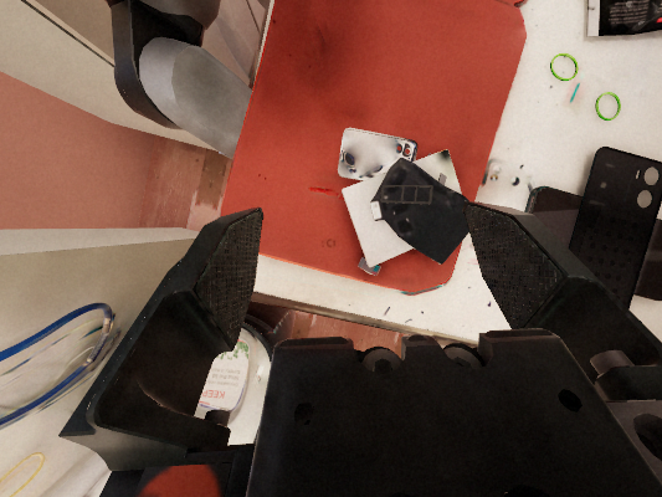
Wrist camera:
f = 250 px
The distance between the lens and the surface at (383, 249) is 19.3 centimetres.
Between the surface at (174, 6) and the black flat sheet near (421, 229), the greater distance from the camera belongs to the surface at (174, 6).
In this image, the depth of the off-white rectangular slab near (375, 239) is roughly 19.2 centimetres.
From the lens, the surface at (45, 209) is about 100.6 centimetres away.
Measured from the camera, the black phone back panel near (614, 185) is 19.8 centimetres away.
In the real scene, the black flat sheet near (421, 229) and the surface at (174, 6) are separated by 33.5 centimetres, point to point.
